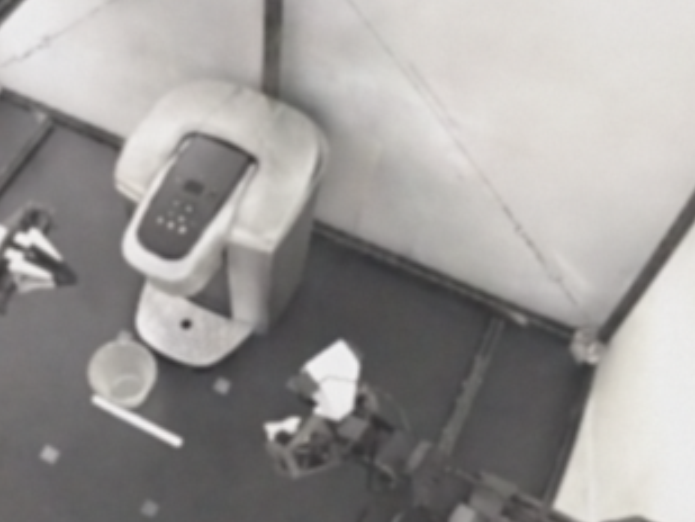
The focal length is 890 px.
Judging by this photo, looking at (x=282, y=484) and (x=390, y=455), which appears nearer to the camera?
(x=390, y=455)

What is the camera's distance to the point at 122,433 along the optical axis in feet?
4.123

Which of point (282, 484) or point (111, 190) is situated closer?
point (282, 484)

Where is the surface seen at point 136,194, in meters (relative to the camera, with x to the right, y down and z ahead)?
(-0.275, -0.086, 1.138)

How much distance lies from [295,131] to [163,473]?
20.37 inches

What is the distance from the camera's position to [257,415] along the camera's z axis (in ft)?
4.250

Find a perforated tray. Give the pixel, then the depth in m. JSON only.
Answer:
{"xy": [199, 320], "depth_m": 1.328}

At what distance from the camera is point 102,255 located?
4.607ft

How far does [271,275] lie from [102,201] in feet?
1.407

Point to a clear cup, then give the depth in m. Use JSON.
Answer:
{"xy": [109, 374], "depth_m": 1.279}

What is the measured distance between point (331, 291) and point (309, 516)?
14.39 inches

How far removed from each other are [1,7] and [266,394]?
87.0cm

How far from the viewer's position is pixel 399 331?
139.0cm

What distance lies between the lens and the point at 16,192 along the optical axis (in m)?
1.448

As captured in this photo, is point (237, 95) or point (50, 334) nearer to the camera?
point (237, 95)

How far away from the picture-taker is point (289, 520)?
121.9cm

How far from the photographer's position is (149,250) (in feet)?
3.547

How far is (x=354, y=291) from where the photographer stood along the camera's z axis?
1419mm

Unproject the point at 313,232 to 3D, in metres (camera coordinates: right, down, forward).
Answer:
(-0.055, -0.046, 1.457)
